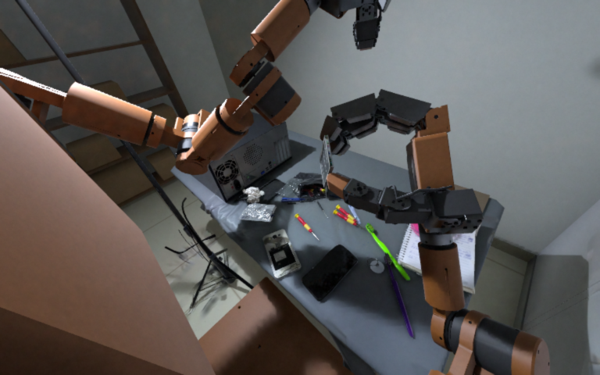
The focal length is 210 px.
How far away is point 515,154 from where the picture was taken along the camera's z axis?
3.218ft

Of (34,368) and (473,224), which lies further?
(473,224)

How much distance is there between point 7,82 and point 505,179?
1.676m

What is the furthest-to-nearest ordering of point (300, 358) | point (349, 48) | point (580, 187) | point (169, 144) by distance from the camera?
point (349, 48) > point (580, 187) > point (300, 358) > point (169, 144)

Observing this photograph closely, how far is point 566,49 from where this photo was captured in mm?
734

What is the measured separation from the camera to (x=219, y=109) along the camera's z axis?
398 mm

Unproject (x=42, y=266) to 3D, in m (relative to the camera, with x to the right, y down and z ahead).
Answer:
(-0.119, 0.037, 0.097)

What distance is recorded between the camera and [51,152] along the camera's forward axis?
0.716 ft

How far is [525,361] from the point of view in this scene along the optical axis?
0.755ft

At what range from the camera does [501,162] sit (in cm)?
103.2

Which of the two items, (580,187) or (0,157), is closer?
(0,157)

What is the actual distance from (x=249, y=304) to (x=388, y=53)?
55.70 inches

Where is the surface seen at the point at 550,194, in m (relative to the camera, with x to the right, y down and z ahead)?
(1.155, 0.031, 0.969)

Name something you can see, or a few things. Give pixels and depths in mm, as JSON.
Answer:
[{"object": "green toothbrush", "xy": [369, 226], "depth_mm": 613}, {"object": "black plastic bag", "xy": [313, 179], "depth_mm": 769}, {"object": "open phone", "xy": [280, 255], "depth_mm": 590}, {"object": "purple brush", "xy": [401, 307], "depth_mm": 455}]

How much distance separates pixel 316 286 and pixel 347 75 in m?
1.307

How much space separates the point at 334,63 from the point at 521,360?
1.514 m

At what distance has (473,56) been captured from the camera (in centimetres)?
90.3

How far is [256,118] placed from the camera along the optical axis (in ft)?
2.988
